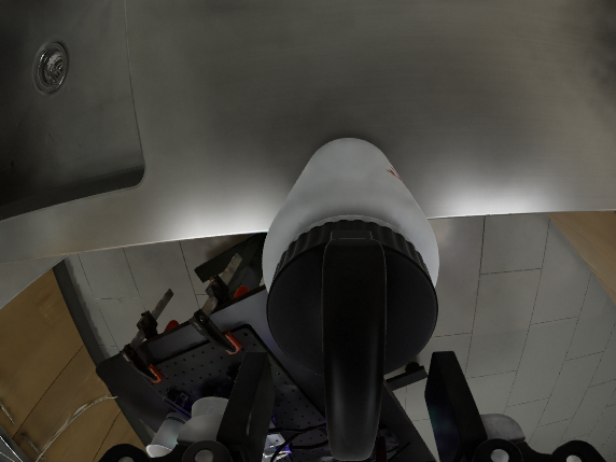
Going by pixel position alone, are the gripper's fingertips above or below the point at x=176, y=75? The gripper's fingertips appear below the point at x=176, y=75 in the photo.
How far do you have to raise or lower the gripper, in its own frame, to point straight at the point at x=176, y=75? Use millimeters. It's 133 millimeters up.
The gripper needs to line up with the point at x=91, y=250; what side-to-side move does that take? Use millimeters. Maybe 346 millimeters to the left.
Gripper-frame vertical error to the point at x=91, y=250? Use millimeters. Move the gripper 65 millimeters down.
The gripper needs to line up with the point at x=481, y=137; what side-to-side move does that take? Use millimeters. Maybe 140 millimeters to the right.
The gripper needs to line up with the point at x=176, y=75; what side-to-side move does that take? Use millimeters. Maybe 177 millimeters to the left.
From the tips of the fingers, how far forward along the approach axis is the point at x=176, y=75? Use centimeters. About 26.0 centimeters.
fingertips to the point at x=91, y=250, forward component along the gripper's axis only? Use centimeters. Around 26.7 centimeters to go.
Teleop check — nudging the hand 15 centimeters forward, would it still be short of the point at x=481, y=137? yes
